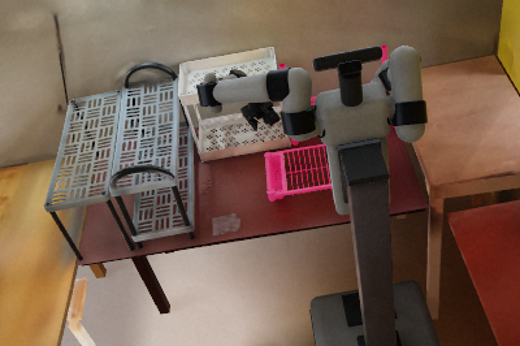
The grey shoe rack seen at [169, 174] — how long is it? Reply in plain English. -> 0.68 m, roughly.
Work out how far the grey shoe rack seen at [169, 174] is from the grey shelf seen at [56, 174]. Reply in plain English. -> Roughly 0.44 m.
